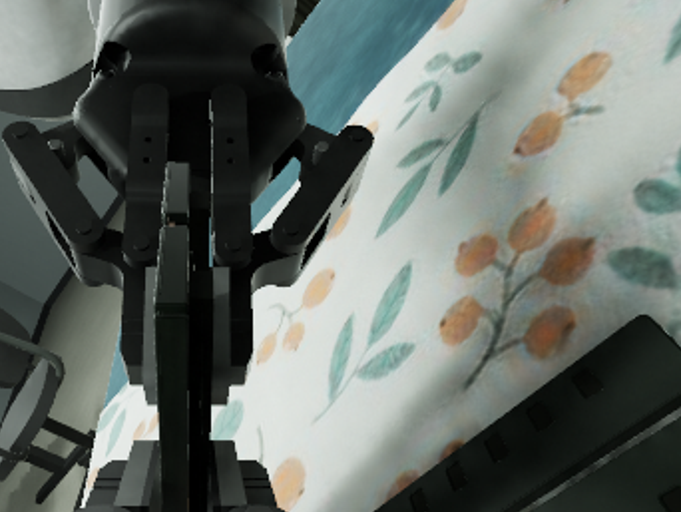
Question: For this photo, is the spot at pixel (554, 459) or the black folding stand at (678, 493) closer to the camera?
Answer: Pretty sure it's the black folding stand at (678, 493).

Question: For this photo, is the spot at pixel (337, 389) or the spot at pixel (132, 182) closer to the camera?
Answer: Pretty sure it's the spot at pixel (132, 182).

Question: For this photo, is the spot at pixel (297, 24) or the spot at pixel (484, 353) closer to the camera?
Answer: Pretty sure it's the spot at pixel (484, 353).

